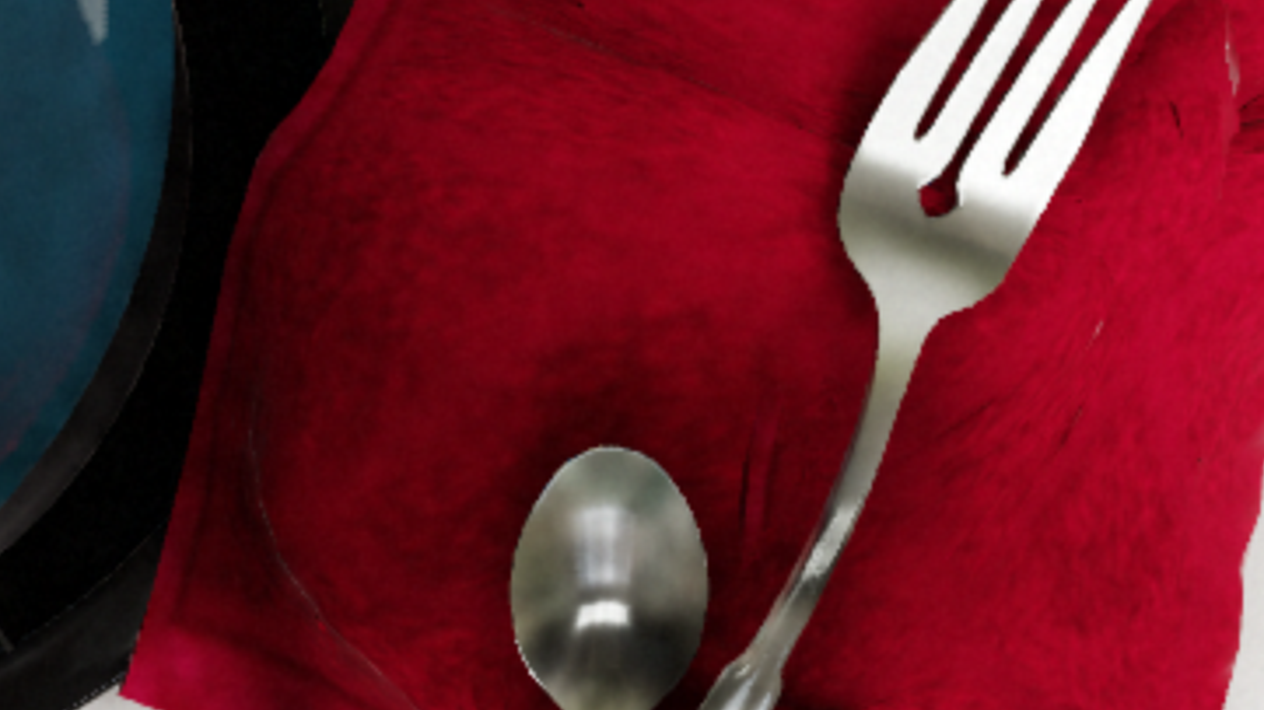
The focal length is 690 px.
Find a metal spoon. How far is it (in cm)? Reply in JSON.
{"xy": [614, 543], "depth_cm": 11.0}
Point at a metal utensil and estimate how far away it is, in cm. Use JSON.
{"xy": [884, 222], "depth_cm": 9.4}
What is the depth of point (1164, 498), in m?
0.105
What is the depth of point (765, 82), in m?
0.098
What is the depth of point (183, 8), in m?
0.130
